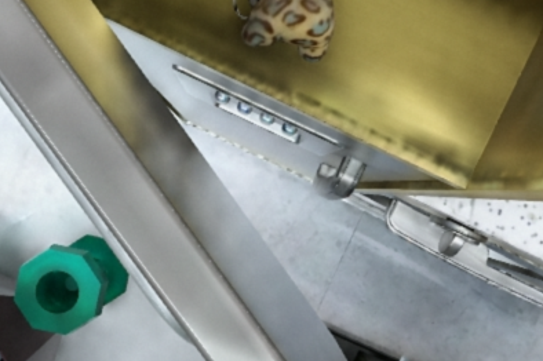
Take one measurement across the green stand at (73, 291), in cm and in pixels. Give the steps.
Real size: about 12.4 cm
Opposite edges: (46, 249), (92, 319)
Apparent size = sqrt((92 - 46)^2 + (319 - 249)^2) = 84 px
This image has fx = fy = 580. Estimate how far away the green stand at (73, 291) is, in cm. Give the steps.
Distance = focal length * real size / apparent size = 580 * 12.4 / 84 = 85.6 cm
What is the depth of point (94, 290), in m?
0.860
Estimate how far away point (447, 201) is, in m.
0.509
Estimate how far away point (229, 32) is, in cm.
31.7
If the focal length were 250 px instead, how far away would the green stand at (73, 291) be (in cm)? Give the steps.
Distance = focal length * real size / apparent size = 250 * 12.4 / 84 = 36.9 cm
